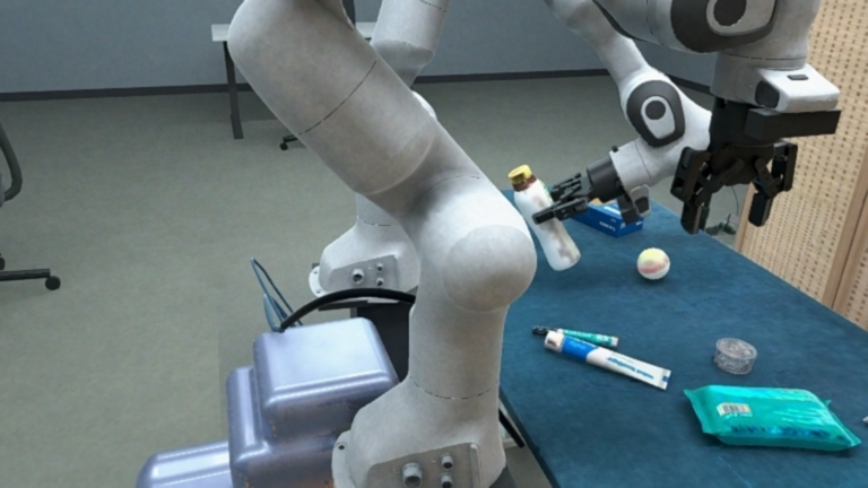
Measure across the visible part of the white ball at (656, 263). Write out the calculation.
Physical span: about 6.3 cm
Edges: (637, 263), (670, 263)
Span in the image = 670 - 637 = 33 px
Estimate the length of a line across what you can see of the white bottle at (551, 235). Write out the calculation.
Physical span: about 19.2 cm
Edges: (523, 180), (567, 267)
Span in the image = sqrt((567 - 523)^2 + (267 - 180)^2) = 97 px
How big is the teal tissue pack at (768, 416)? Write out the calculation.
Physical span: about 19.9 cm
Edges: (696, 412), (840, 421)
Span in the image = sqrt((840 - 696)^2 + (421 - 412)^2) = 144 px
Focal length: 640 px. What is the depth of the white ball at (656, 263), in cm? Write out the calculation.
Distance from the camera = focal length * physical span / span in the image = 640 * 6.3 / 33 = 122.2 cm
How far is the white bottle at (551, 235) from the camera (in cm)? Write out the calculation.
Distance from the camera = focal length * physical span / span in the image = 640 * 19.2 / 97 = 126.7 cm
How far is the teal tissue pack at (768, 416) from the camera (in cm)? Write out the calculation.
Distance from the camera = focal length * physical span / span in the image = 640 * 19.9 / 144 = 88.4 cm
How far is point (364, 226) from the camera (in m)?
1.18
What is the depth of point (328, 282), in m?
1.19
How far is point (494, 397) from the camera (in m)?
0.76
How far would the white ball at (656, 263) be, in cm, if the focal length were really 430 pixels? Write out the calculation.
Distance from the camera = focal length * physical span / span in the image = 430 * 6.3 / 33 = 82.1 cm
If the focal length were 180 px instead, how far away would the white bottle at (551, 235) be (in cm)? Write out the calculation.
Distance from the camera = focal length * physical span / span in the image = 180 * 19.2 / 97 = 35.6 cm
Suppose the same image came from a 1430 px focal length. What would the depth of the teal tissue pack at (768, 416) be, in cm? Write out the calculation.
Distance from the camera = focal length * physical span / span in the image = 1430 * 19.9 / 144 = 197.6 cm
